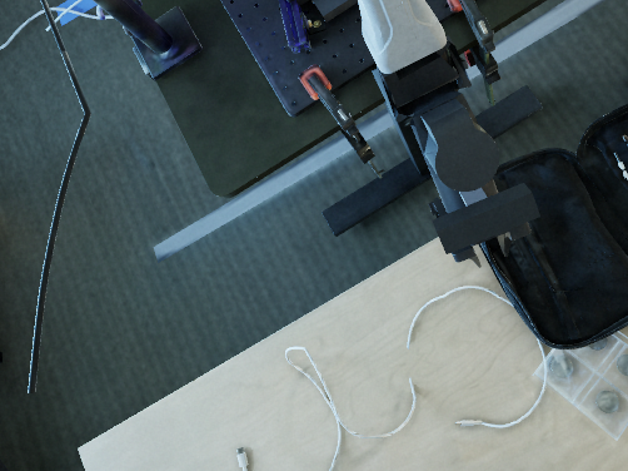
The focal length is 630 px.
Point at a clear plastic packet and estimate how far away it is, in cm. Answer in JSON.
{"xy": [613, 370], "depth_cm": 70.5}
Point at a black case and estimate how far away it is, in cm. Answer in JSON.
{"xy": [608, 277], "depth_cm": 71.3}
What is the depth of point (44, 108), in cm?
188.0
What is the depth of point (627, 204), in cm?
74.0
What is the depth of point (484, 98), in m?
1.618
